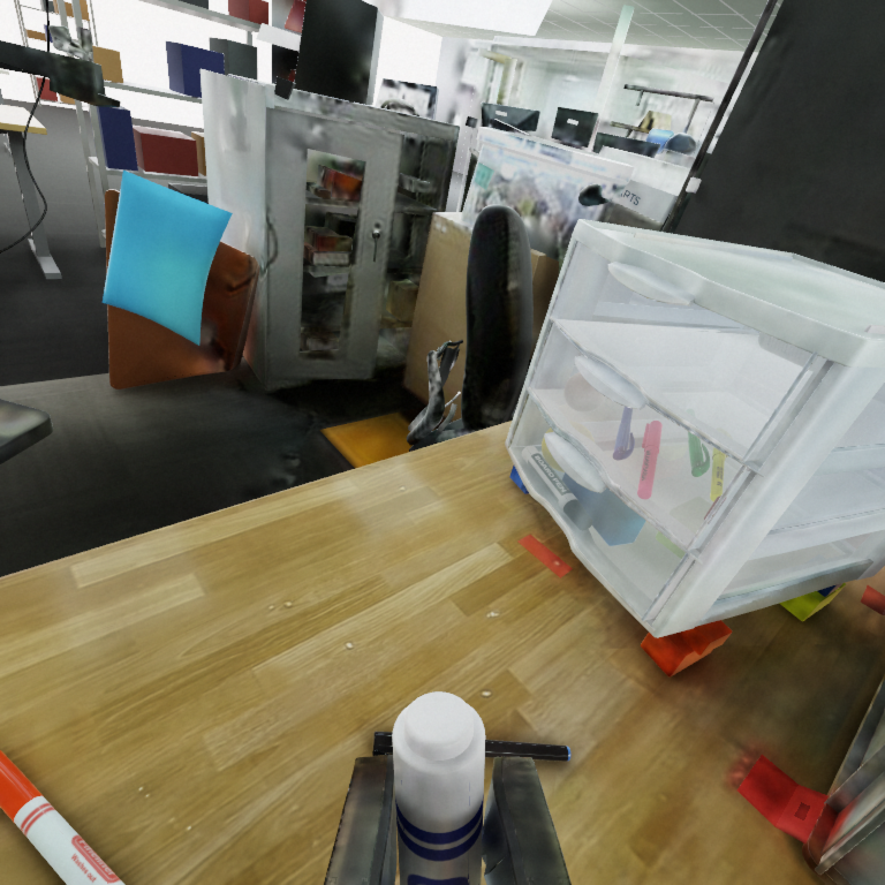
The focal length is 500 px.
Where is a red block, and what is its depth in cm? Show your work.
Location: (691, 647)
Edges: (652, 659), (716, 621)
Size in the image = √((716 − 652)² + (659 − 621)²) = 74 px
Actual size ≈ 6.3 cm
Depth = focal length × actual size ÷ size in the image = 500 × 6.3 ÷ 74 = 42.6 cm
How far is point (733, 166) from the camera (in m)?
1.163
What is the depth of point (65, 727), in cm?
31.0
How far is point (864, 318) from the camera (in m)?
0.334
